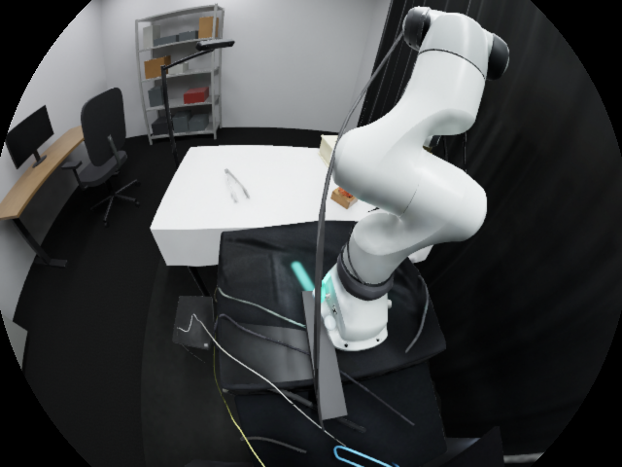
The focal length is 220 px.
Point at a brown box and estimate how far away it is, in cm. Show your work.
Pixel: (346, 204)
Edges: (332, 191), (353, 205)
Span in pixels = √((353 - 332)² + (205 - 191)²) = 25 px
Physical span ≈ 10.1 cm
Distance from the camera = focal length × physical span / span in pixels = 220 × 10.1 / 25 = 88.9 cm
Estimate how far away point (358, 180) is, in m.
0.275
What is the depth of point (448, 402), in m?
0.901
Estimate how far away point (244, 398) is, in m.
0.395
